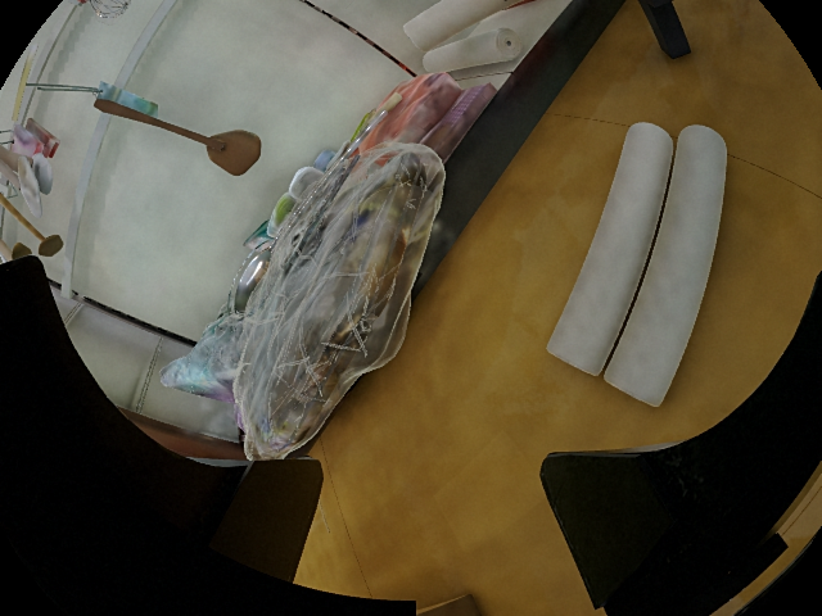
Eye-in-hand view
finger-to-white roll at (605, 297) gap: 23.1 centimeters
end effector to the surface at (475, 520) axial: 14.1 centimeters
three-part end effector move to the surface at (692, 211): right 24.2 centimeters, up 10.6 centimeters, forward 12.9 centimeters
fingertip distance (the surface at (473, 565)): 32.2 centimeters
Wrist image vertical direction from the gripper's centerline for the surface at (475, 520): down
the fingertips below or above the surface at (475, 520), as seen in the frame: above
